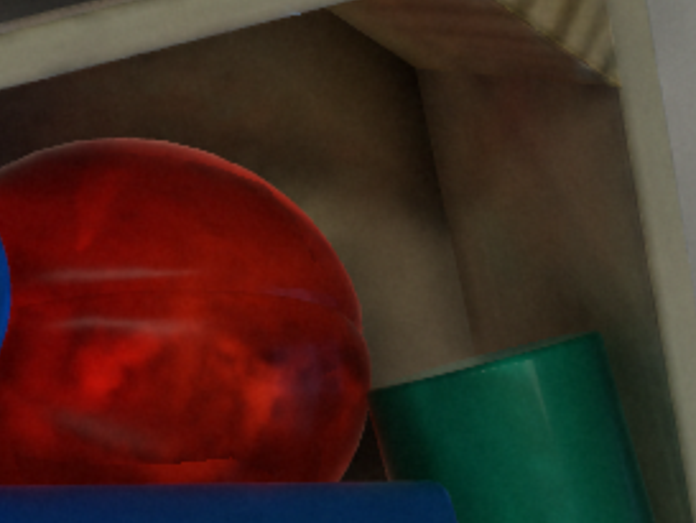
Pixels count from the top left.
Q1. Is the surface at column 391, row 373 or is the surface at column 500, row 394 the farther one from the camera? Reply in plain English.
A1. The surface at column 391, row 373 is further.

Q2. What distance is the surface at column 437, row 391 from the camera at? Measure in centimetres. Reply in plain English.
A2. Around 16 cm.

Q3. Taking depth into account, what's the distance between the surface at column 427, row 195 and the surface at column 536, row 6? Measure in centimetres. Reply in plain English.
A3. roughly 7 cm

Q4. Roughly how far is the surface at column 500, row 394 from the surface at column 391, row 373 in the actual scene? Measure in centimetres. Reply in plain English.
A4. Just about 5 cm.

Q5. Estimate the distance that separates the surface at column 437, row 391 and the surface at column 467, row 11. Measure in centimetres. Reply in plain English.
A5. My estimate is 4 cm.

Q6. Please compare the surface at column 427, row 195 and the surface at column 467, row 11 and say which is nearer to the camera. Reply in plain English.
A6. It looks like the surface at column 467, row 11 is nearer.

